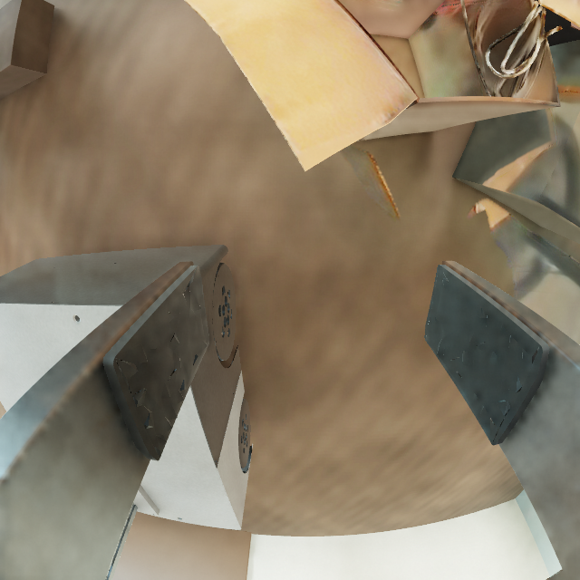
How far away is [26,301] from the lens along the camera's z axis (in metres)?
0.296

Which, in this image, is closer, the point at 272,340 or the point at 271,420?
the point at 272,340

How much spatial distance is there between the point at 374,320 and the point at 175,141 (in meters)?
0.590

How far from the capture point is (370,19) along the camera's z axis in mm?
356

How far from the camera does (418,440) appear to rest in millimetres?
833

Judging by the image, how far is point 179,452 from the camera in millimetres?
381

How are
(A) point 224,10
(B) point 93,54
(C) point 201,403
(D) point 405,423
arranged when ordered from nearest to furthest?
(A) point 224,10 → (C) point 201,403 → (B) point 93,54 → (D) point 405,423

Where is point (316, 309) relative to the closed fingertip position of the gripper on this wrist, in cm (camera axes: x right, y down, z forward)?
(5.1, 4.0, 57.2)

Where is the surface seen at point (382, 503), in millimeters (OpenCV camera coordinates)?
(413, 949, 1012)

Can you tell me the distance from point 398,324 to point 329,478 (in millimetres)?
672

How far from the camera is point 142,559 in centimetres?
88.1

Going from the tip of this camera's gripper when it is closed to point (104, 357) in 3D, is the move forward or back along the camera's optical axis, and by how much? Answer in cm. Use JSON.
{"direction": "back", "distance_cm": 4.3}

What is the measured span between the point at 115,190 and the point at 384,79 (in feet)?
1.967

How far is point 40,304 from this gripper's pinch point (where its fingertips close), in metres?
0.403

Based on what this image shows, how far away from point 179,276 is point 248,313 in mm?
598

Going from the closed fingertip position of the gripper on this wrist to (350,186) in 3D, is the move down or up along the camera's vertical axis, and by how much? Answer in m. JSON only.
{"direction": "up", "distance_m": 0.210}

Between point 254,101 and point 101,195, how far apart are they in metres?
0.402

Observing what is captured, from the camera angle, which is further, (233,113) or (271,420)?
(271,420)

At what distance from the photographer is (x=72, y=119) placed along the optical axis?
0.478m

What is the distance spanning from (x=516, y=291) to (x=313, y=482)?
93.6 cm

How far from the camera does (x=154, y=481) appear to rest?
0.428 metres

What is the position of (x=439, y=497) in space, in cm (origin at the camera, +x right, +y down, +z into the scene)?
(71.3, 99.1, 102.3)

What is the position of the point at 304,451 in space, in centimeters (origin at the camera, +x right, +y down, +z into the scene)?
(4.8, 52.4, 84.6)

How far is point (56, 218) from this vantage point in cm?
57.2

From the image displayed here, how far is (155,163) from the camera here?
1.743 ft

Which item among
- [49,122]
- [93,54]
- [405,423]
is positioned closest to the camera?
[93,54]

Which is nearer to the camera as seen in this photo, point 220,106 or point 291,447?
point 220,106
